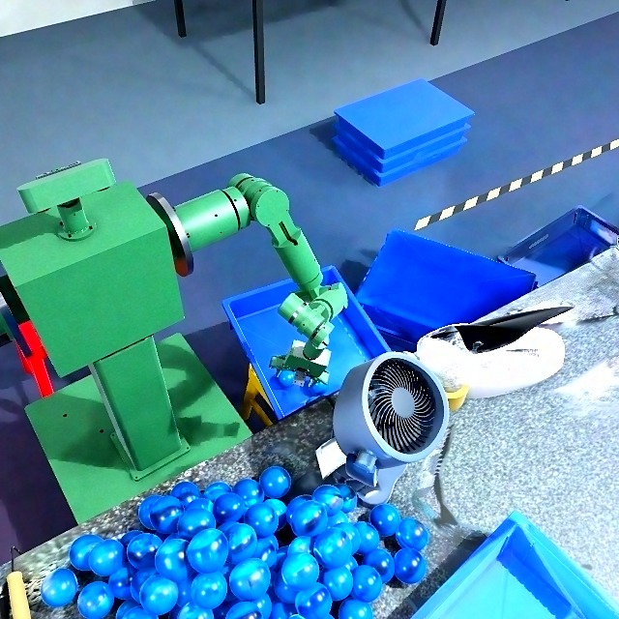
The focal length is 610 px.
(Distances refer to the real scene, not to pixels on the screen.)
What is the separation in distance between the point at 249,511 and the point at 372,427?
297mm

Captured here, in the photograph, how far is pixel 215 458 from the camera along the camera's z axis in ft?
4.393

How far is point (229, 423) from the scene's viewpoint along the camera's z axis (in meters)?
1.883

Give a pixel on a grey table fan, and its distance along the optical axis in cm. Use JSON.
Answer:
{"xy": [405, 394], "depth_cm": 117.8}

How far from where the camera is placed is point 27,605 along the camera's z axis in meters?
1.116

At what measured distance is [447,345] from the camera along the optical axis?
4.594 ft

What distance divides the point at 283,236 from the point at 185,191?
1824mm

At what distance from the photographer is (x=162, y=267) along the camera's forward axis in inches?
49.67

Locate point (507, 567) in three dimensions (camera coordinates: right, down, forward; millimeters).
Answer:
(391, 510, 1204)

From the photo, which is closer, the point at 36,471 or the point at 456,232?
the point at 36,471

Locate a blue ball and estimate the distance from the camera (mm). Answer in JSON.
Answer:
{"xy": [277, 488], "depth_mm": 1244}

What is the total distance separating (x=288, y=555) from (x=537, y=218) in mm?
2435

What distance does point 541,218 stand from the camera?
120.16 inches

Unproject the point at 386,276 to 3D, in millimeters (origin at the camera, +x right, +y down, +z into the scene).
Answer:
(288, -125, 2279)

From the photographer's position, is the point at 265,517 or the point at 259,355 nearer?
the point at 265,517

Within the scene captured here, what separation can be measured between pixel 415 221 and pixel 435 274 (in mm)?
777

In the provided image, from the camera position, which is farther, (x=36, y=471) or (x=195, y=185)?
(x=195, y=185)

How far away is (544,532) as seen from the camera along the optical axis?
1.255 meters

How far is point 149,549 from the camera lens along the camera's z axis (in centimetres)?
111.6
